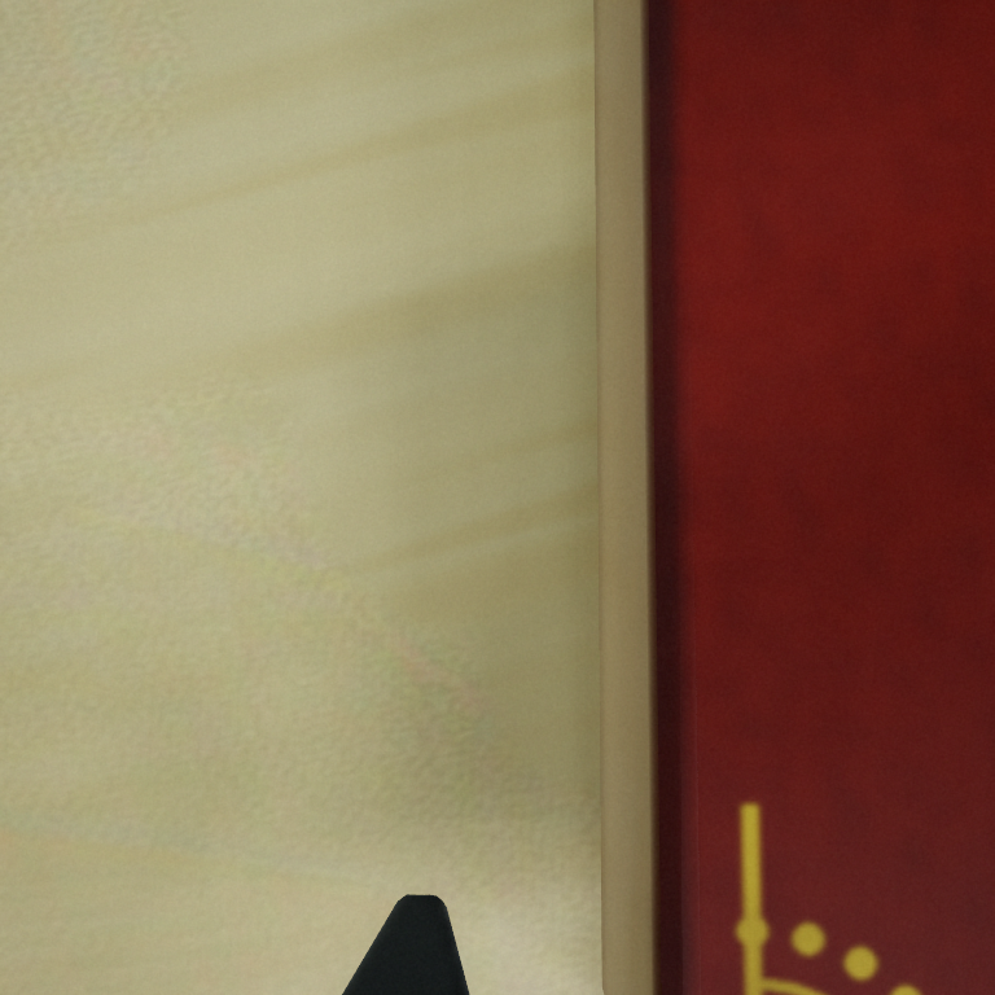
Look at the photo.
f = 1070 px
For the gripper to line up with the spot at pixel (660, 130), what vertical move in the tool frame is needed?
A correction of 8.2 centimetres up.
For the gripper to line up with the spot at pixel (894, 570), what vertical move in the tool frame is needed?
It's 4.3 centimetres up.
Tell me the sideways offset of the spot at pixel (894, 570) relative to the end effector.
About 4.8 centimetres right.
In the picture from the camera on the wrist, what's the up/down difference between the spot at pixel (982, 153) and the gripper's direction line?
Around 8.0 centimetres up, I think.
